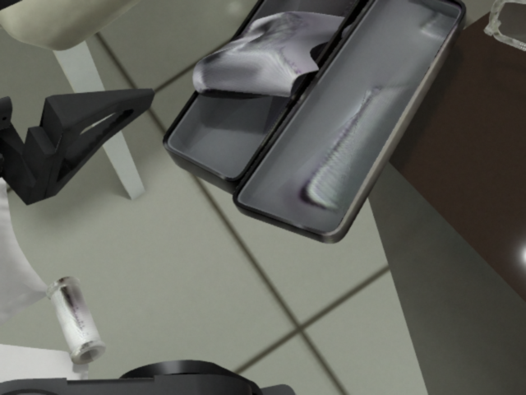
Prompt: Please work out how wide the white thread spool at (61, 290) is.
Response: 1.9cm

Prompt: How long is the white thread spool at (61, 290) from one end to the other?
Response: 5.3cm

